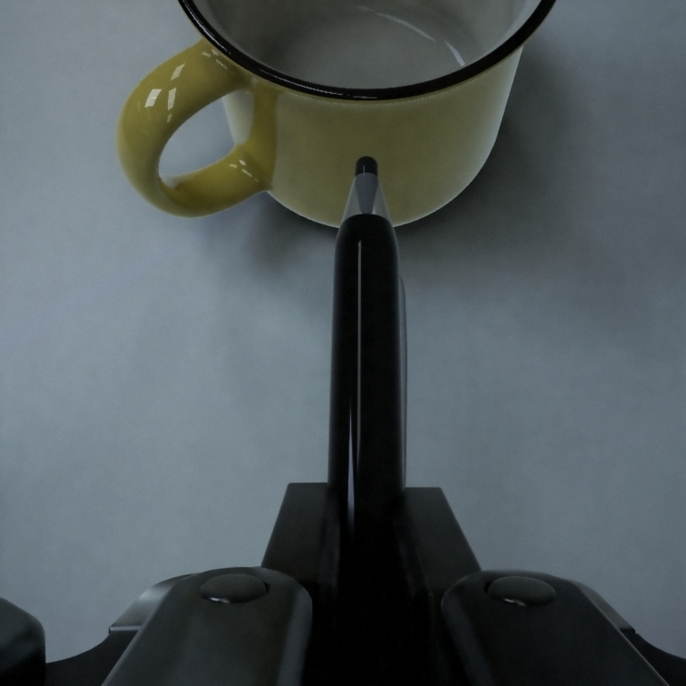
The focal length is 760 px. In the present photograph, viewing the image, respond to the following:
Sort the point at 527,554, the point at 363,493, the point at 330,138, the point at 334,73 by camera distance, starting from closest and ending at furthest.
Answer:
the point at 363,493, the point at 330,138, the point at 527,554, the point at 334,73

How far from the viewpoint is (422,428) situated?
234mm

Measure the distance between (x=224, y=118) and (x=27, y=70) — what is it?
0.074 metres

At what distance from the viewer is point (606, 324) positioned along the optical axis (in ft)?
0.793

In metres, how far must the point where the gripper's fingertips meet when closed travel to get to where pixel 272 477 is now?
0.130

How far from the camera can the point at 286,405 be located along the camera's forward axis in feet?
0.776

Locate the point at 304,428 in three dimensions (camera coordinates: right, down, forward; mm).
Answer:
(-12, 26, 234)

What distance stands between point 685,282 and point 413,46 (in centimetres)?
12.0

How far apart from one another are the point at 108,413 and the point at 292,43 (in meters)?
0.138

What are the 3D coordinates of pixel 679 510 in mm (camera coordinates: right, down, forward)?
(99, 49, 226)

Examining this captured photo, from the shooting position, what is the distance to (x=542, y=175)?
25.7 centimetres

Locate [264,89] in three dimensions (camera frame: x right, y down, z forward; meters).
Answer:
(-0.019, -0.061, 0.183)

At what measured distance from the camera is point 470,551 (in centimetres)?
7.6

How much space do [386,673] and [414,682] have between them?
0.019m

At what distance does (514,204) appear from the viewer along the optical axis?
0.254m

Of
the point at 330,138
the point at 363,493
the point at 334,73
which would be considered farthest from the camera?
the point at 334,73

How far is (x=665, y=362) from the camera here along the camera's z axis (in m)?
0.238

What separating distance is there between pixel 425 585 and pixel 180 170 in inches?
8.53

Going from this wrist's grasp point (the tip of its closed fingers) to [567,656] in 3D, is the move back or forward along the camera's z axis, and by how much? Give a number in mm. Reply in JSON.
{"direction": "back", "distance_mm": 55}

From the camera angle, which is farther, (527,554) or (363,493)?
(527,554)

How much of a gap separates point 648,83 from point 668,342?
94 millimetres

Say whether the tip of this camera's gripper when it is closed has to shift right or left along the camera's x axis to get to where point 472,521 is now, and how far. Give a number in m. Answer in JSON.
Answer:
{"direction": "right", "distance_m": 0.036}

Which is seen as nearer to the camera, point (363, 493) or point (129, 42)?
point (363, 493)

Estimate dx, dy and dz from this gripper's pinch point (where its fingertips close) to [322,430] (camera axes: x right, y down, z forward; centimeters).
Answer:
(-0.9, -0.3, 13.1)

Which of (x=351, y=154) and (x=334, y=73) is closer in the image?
(x=351, y=154)

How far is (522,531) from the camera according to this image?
22.5 centimetres

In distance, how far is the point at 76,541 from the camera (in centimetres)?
22.6
